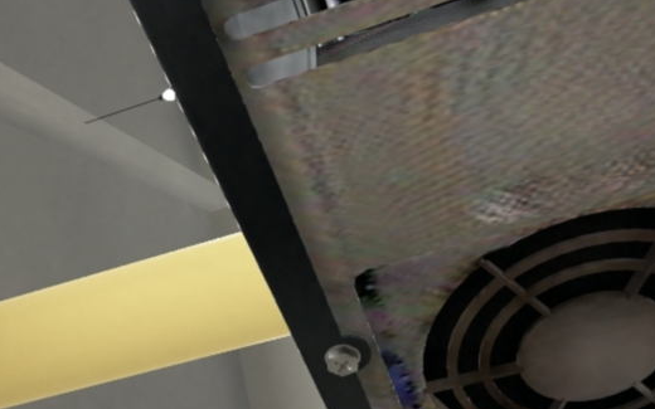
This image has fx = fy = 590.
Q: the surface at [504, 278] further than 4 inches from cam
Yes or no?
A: yes
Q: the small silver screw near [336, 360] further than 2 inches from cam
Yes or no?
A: yes
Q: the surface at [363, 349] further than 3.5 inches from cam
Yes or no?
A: yes
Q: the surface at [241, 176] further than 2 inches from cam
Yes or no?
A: yes
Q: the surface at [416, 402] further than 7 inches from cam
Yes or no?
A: no
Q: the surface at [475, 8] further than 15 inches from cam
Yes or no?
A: no
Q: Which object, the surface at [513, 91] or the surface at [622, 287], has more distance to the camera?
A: surface at [622, 287]
